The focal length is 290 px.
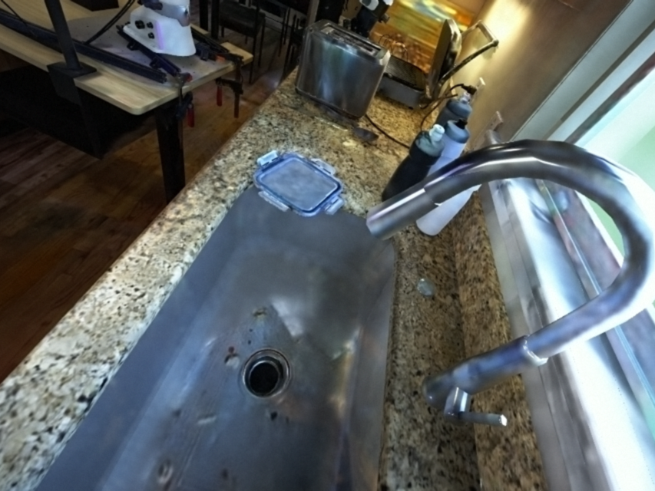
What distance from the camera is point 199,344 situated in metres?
0.661

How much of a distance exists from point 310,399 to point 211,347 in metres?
0.252

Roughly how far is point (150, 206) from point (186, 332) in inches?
50.40

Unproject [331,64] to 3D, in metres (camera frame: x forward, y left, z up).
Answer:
(0.892, -0.014, 0.554)

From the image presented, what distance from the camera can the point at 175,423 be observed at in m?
0.566

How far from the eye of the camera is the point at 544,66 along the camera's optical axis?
669 mm

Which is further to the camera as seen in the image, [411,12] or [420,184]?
[411,12]

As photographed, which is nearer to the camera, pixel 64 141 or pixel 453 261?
pixel 453 261

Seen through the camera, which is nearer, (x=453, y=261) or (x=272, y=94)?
(x=453, y=261)

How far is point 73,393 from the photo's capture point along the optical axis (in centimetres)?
35.9

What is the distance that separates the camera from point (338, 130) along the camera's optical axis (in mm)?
935

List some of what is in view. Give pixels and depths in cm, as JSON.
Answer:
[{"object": "dark serving spoon", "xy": [365, 136], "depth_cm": 95.0}, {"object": "blue container lid", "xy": [315, 192], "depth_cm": 70.1}, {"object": "silver toaster", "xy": [326, 51], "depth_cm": 87.2}, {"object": "chair", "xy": [228, 18], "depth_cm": 250.1}, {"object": "open grill", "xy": [437, 71], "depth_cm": 113.3}]

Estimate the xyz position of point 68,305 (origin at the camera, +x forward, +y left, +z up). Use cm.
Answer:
(124.3, 106.5, -24.8)

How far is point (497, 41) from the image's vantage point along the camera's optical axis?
0.965 meters

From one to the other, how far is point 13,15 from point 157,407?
1231mm

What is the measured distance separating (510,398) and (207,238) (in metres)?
0.569

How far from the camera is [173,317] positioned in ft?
1.907

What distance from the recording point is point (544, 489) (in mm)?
343
